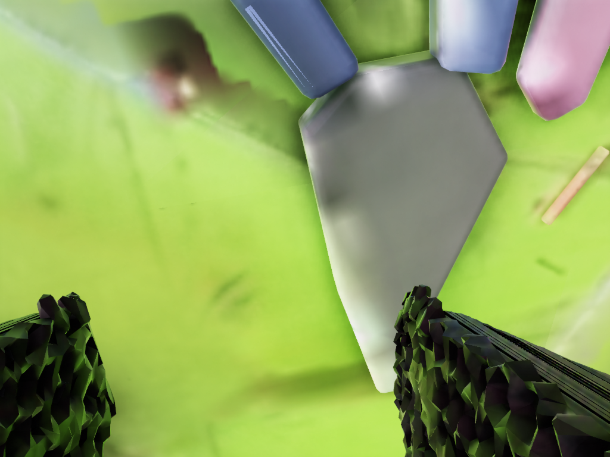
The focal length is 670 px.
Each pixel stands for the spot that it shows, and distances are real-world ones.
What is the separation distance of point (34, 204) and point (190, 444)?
0.092 m

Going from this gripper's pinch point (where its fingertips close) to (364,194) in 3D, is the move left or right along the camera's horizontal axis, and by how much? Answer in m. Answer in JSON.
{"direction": "right", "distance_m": 0.020}

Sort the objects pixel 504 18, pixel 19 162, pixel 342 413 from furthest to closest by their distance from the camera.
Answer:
pixel 342 413, pixel 19 162, pixel 504 18

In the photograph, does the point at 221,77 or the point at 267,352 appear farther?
the point at 267,352

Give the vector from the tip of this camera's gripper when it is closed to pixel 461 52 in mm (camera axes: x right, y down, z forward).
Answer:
(40, -53, 64)

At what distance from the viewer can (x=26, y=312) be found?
18.9 centimetres

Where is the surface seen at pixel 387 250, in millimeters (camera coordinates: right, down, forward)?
(21, 6, 169)

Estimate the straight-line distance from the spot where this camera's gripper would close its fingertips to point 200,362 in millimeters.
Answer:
125

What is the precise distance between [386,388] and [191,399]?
0.200 ft

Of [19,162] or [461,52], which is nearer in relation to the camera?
[461,52]

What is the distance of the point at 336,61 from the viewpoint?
144 mm

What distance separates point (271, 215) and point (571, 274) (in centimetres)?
8.8

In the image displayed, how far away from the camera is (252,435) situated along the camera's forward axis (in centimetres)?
21.5

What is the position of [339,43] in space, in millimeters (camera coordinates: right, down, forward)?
(7, -39, 143)

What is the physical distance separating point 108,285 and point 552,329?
0.429 ft

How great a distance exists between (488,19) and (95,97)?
0.092 m

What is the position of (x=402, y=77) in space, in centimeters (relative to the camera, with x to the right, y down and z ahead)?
(2.2, -3.4, 15.0)

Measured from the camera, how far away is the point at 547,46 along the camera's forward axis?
0.477 ft

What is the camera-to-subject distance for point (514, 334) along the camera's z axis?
0.664 ft

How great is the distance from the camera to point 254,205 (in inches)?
6.97

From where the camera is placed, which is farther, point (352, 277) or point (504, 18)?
point (352, 277)

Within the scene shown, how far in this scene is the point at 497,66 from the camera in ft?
0.482

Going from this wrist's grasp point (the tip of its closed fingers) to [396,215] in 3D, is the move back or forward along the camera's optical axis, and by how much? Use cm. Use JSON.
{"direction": "forward", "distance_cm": 8.4}

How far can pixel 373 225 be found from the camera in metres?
0.165

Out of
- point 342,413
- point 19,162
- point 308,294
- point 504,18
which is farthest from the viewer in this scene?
point 342,413

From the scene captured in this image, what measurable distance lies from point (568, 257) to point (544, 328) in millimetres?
25

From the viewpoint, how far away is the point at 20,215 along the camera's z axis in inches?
6.87
